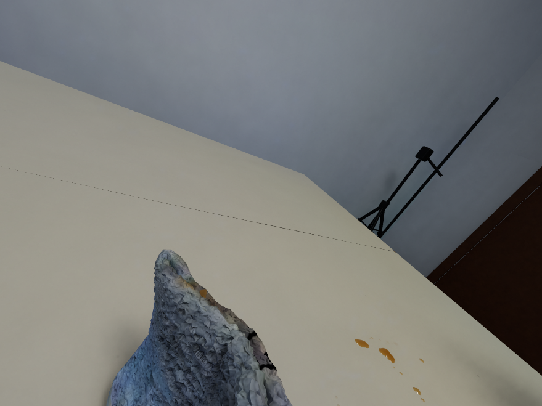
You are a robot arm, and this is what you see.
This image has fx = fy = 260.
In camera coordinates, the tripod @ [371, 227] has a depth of 77 inches.
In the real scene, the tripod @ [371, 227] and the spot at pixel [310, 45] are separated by 48 inches, point to point.
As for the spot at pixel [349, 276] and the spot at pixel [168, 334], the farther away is the spot at pixel [349, 276].
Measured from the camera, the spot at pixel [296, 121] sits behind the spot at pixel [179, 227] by 48 inches.
